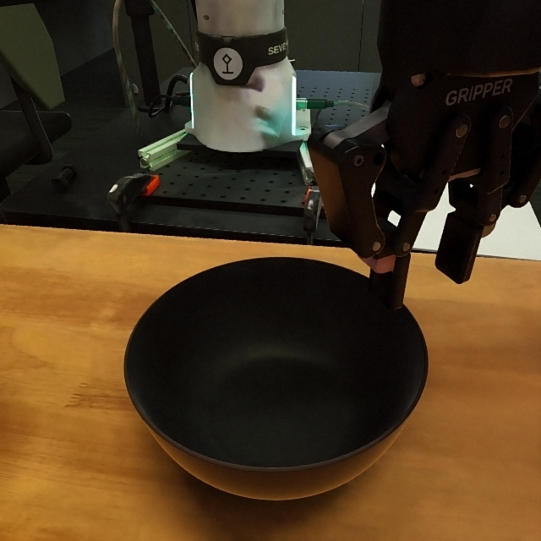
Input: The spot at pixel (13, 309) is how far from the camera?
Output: ~42.4 cm
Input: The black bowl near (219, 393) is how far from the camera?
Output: ~33.8 cm
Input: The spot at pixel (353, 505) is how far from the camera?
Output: ~27.5 cm
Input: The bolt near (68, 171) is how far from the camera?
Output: ~69.1 cm
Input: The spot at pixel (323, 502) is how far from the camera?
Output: ~27.8 cm
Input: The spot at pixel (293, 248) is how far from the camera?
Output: ~49.0 cm
